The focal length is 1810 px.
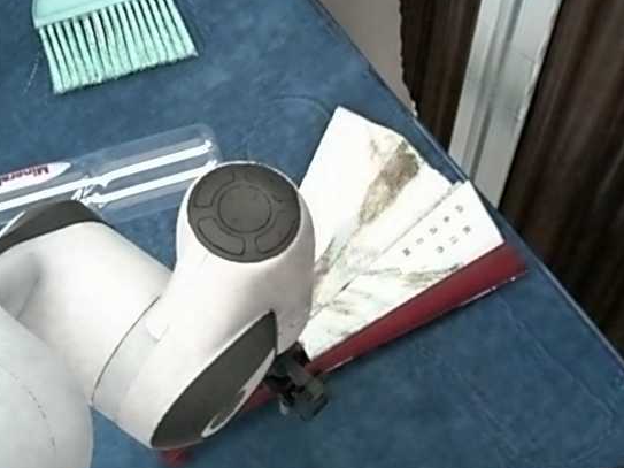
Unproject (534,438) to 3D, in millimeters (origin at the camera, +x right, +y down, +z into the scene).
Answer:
(173, 159, 1413)

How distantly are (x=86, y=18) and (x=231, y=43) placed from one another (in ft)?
0.405

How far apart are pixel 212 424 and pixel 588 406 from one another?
1.363ft

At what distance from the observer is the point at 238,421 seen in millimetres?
1415

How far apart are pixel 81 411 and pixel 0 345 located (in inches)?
2.02

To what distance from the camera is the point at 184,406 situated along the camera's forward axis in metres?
1.082

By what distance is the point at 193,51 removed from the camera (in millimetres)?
1516

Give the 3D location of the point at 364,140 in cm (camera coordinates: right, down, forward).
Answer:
(4.3, -7.6, 148.1)

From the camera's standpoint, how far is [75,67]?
4.971 ft

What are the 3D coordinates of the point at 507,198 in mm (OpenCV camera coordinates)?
(207, -38, 1922)

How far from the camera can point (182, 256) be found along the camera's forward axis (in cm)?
108.1

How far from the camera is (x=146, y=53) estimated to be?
1523 mm

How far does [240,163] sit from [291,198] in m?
0.038

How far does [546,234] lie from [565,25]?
1.275ft

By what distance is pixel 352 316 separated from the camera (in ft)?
4.677

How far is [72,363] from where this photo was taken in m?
1.097

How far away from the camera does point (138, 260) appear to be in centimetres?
111.6
